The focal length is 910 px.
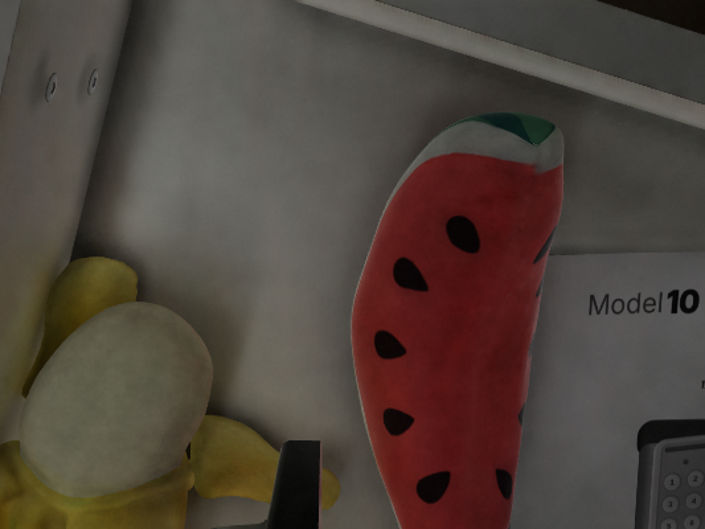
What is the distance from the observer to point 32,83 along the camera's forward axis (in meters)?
0.203

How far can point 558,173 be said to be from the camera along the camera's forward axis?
8.76 inches

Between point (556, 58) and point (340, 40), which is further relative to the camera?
point (340, 40)

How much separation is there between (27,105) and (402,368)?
11.6 centimetres

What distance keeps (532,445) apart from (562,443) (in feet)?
0.033

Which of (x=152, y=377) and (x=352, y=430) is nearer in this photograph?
(x=152, y=377)

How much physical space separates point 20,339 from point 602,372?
178 millimetres

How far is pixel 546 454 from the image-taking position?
29.7 centimetres

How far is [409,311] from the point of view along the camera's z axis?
24.0 centimetres

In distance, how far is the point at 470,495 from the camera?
9.92 inches

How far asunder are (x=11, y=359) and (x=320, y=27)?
0.131 meters

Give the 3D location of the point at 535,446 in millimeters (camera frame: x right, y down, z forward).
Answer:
(59, 59, 296)

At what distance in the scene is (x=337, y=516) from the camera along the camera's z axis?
0.307m

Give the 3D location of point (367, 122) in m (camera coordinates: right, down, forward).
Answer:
(0.004, -0.044, 0.279)

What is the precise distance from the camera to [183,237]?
286 millimetres

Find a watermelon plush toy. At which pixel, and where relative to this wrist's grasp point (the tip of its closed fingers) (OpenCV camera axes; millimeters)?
[496,225], offset (6, -48, 56)

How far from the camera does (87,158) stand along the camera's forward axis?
0.273 metres

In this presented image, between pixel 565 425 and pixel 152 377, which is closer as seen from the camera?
pixel 152 377
